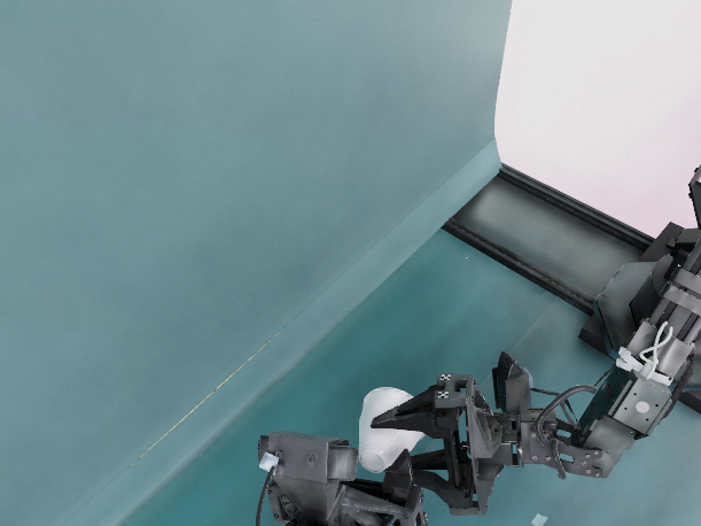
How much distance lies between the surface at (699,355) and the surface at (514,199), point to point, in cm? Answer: Somewhere around 39.5 centimetres.
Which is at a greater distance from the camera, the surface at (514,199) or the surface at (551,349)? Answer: The surface at (514,199).
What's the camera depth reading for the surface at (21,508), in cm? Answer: Roughly 69.2 centimetres from the viewpoint.
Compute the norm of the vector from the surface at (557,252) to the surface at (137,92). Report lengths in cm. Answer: roughly 77.0 centimetres
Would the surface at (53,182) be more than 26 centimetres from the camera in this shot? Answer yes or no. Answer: yes
